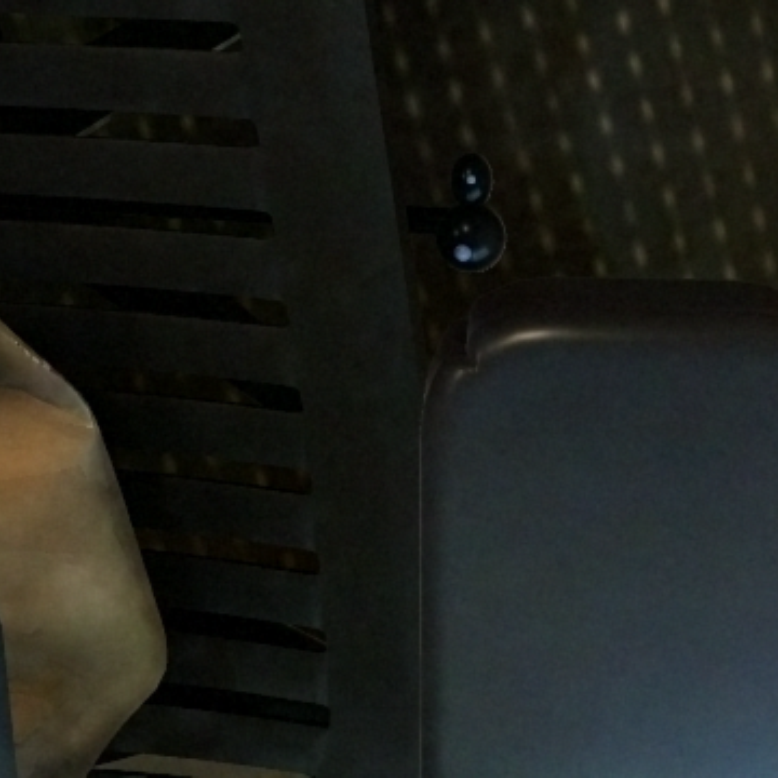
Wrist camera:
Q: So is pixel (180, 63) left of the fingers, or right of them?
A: Pretty sure it's left.
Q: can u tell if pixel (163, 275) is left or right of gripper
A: Left, that's it.
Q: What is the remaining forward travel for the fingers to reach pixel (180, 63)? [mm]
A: About 301 millimeters along the axis.
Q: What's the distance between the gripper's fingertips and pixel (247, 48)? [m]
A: About 0.310 meters from pixel (247, 48).
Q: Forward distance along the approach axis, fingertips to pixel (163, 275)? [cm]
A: Looks like 31.2 centimeters.
